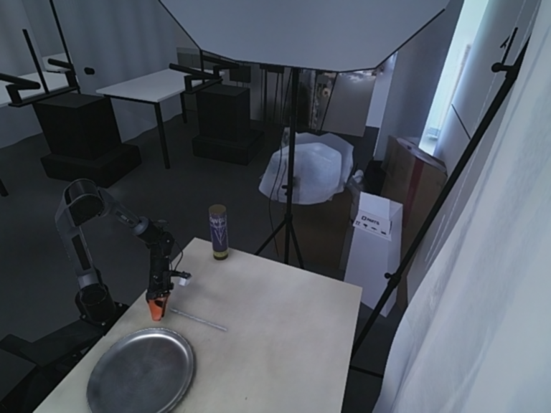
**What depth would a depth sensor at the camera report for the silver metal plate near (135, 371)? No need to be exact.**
0.82m

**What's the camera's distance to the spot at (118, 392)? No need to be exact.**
0.78m

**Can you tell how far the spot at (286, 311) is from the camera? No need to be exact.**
1.00m

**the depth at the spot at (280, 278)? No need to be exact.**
1.12m

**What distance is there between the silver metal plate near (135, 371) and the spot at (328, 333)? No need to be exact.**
0.55m

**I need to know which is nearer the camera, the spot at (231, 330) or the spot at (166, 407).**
the spot at (166, 407)

